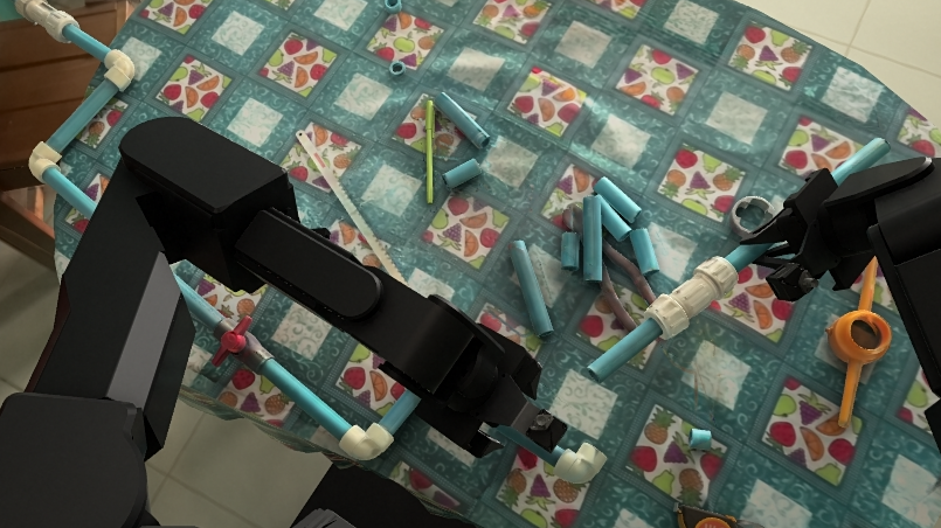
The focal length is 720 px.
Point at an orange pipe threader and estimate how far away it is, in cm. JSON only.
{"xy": [845, 349], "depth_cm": 79.7}
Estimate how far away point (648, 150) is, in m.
0.92
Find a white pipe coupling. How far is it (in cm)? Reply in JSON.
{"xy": [696, 292], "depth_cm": 73.5}
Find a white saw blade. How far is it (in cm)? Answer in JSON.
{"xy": [374, 241], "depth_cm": 91.0}
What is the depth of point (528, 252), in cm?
88.9
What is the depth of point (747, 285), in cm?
85.3
